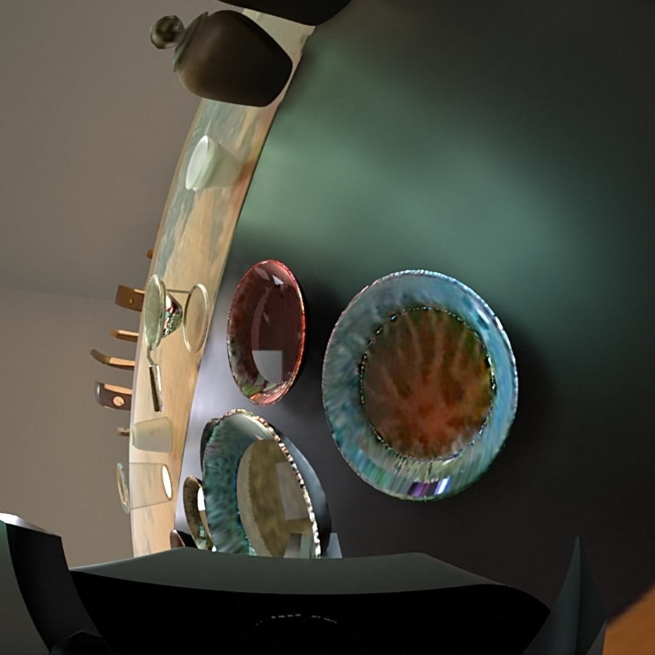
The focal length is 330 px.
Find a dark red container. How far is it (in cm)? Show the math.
Pixel: (275, 324)
Opposite edges: (269, 260), (269, 405)
Apparent span = 405 - 260 = 145 px
Physical span ≈ 8.2 cm
Depth = focal length × physical span / apparent span = 330 × 8.2 / 145 = 18.7 cm
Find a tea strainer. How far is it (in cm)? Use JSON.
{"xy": [157, 313], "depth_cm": 33.5}
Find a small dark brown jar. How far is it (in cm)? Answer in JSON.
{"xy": [222, 64], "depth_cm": 20.7}
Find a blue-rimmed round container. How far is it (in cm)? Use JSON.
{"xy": [410, 330], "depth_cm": 12.8}
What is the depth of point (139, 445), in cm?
37.3
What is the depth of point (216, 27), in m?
0.187
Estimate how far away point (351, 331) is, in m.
0.143
